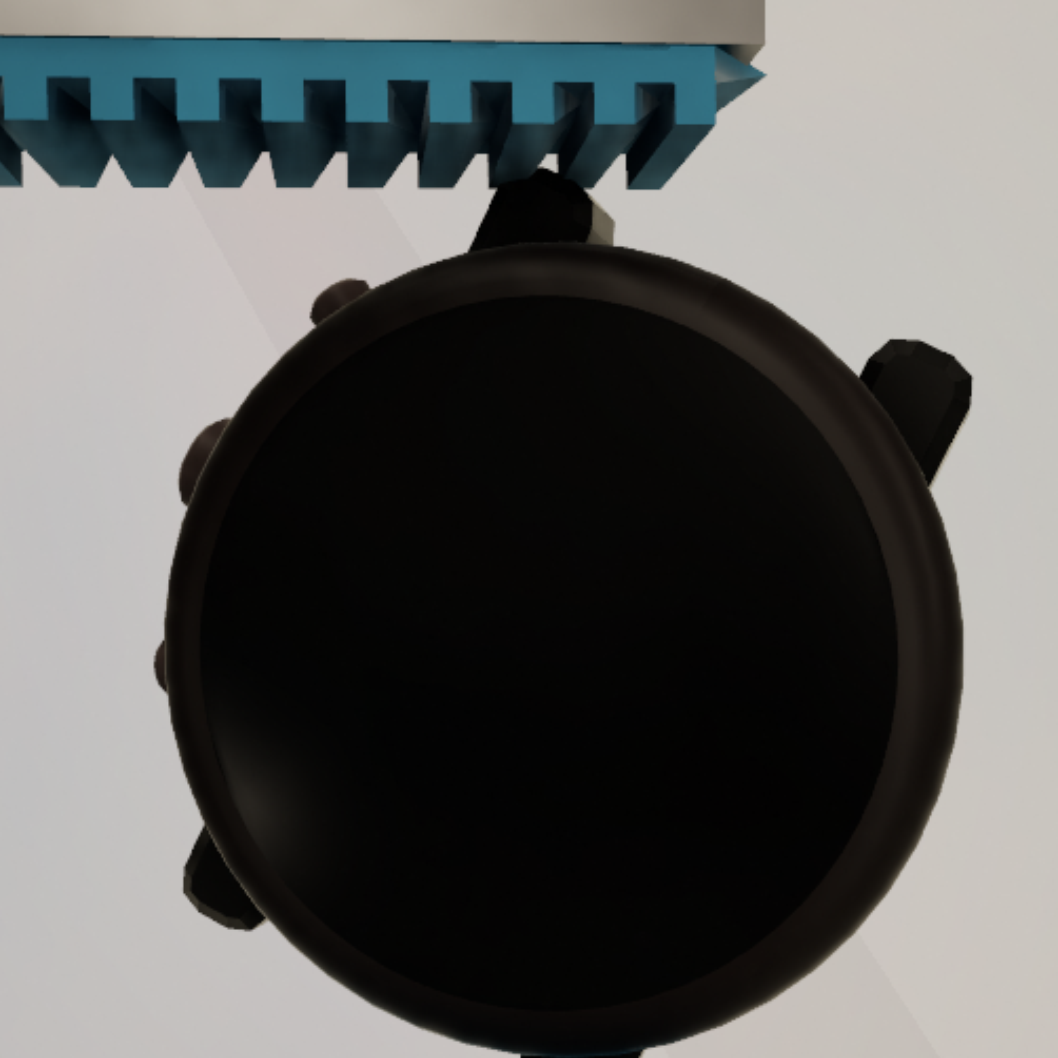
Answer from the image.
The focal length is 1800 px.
Determine whether the black watch case @ 627,799 is wider than 7 centimetres. Answer yes or no.
No
Looking at this photo, what's the depth of the black watch case @ 627,799?
9.5 centimetres
